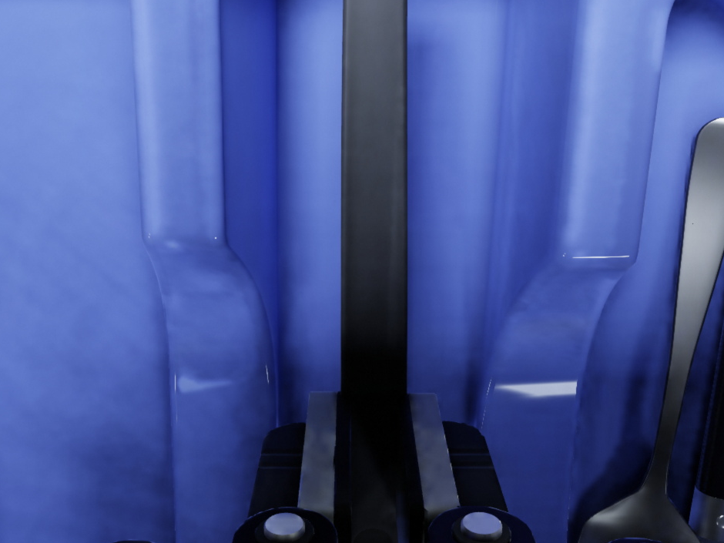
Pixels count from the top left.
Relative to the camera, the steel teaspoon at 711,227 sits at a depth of 17.0 centimeters.
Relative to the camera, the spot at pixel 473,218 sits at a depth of 17.5 centimeters.
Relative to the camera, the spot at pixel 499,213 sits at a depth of 16.7 centimeters.
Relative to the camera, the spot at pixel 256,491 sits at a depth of 11.4 centimeters.
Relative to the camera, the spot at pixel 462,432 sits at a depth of 13.0 centimeters.
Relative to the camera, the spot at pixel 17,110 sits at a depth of 16.9 centimeters.
